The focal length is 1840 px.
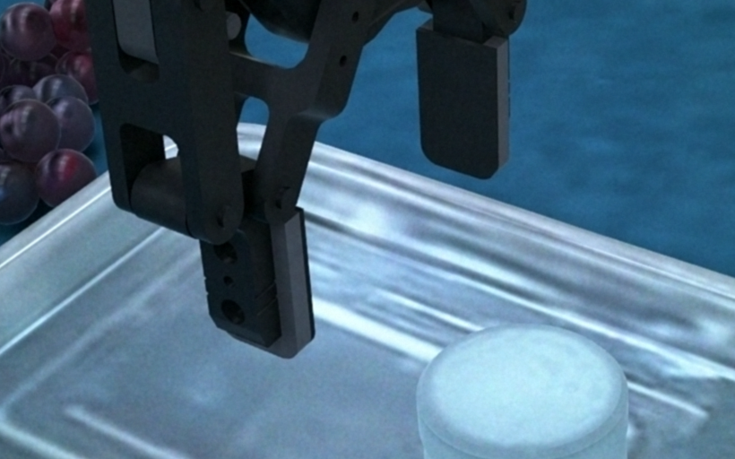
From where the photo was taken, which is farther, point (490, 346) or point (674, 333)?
point (674, 333)

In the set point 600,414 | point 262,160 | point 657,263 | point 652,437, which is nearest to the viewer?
point 262,160

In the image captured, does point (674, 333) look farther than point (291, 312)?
Yes

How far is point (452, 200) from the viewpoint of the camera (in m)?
0.575

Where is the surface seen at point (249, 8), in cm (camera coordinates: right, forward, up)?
(-2.4, 37.5, 4.5)

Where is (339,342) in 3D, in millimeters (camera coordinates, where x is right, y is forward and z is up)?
(-8, 548, -34)

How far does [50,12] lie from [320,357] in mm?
193

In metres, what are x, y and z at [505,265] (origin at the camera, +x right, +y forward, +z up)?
(0.042, 0.563, -0.011)

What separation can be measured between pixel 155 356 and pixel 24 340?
4.3cm

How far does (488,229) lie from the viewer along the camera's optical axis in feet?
1.858

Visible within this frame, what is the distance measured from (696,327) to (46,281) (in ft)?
0.654

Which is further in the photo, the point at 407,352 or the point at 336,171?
the point at 336,171

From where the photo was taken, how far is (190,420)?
524mm

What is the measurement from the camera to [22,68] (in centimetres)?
66.4

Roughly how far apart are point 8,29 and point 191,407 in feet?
0.630

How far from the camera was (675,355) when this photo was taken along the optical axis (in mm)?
531

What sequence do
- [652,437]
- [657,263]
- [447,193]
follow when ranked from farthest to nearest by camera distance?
1. [447,193]
2. [657,263]
3. [652,437]

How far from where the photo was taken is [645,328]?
0.538 metres

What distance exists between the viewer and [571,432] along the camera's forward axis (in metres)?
0.440

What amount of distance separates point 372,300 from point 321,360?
0.103ft

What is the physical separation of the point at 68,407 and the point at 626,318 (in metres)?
0.165

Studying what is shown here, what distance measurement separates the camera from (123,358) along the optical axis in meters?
0.549

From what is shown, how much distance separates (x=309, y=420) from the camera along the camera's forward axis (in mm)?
520
